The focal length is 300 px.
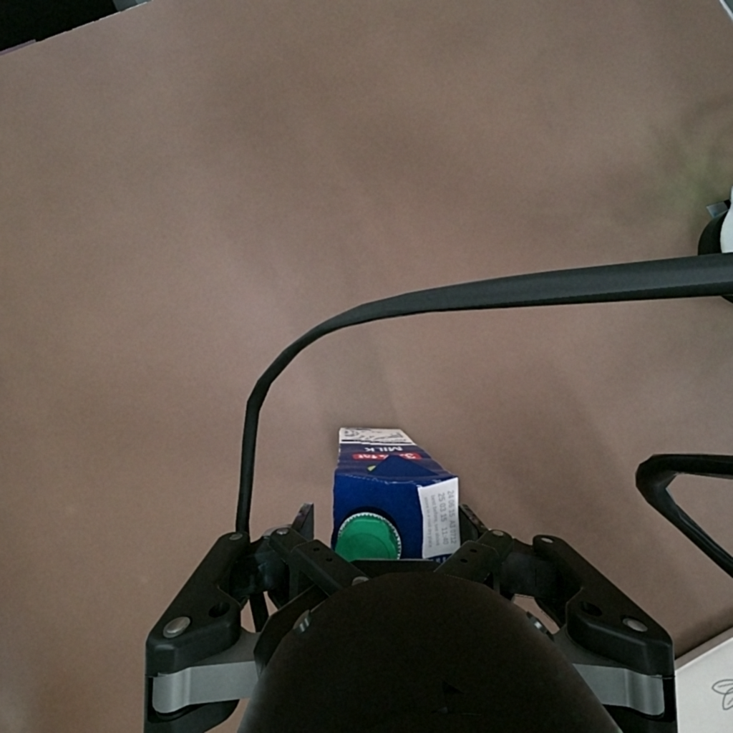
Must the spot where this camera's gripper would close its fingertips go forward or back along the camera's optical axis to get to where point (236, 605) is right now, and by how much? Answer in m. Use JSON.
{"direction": "back", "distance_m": 0.101}

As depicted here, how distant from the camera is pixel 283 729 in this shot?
0.042 meters

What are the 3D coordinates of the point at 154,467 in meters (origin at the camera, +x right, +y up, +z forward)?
(-0.254, -0.121, 0.355)

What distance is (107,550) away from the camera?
344mm

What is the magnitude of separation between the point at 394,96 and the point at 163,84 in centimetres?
31.8

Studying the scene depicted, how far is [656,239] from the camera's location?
0.390 meters

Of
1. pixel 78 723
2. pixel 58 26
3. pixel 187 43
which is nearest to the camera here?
pixel 78 723

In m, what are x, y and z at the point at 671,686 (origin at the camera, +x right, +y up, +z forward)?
(0.079, -0.083, 0.076)

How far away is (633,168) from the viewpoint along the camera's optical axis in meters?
0.400

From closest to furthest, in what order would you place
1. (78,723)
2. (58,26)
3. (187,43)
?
(78,723), (187,43), (58,26)

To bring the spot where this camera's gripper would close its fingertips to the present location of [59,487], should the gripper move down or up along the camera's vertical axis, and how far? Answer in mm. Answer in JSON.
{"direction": "down", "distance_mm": 50}

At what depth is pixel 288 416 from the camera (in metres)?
0.362

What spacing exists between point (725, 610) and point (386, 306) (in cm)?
57.5

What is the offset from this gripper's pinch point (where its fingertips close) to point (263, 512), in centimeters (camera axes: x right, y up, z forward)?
(-13.2, -7.9, 15.9)

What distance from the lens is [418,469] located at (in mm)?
172

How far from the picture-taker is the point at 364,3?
424 mm

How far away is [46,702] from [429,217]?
69.2 cm

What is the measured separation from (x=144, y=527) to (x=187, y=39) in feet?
2.140

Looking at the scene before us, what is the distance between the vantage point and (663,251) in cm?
38.8

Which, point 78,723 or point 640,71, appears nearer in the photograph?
point 78,723

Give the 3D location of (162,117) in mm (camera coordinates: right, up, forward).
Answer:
(-278, 340, 403)

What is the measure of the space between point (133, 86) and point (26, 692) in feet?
2.391

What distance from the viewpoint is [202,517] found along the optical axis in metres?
0.349

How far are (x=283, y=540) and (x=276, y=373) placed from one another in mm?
74

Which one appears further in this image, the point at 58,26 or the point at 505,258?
the point at 58,26

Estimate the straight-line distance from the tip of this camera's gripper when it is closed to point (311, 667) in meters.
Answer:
0.150
